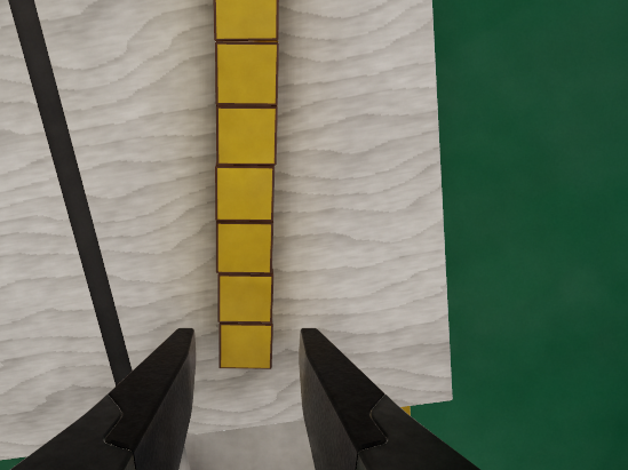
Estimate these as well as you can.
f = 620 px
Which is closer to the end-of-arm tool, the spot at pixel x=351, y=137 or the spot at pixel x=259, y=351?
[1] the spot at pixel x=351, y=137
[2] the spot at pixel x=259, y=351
[2] the spot at pixel x=259, y=351
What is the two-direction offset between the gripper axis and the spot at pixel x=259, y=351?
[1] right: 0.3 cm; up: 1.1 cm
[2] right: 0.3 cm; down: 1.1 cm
[2] right: 0.3 cm; down: 1.1 cm
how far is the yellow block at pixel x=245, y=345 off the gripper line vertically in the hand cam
Down: 1.0 cm
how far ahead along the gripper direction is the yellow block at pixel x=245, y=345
0.7 cm
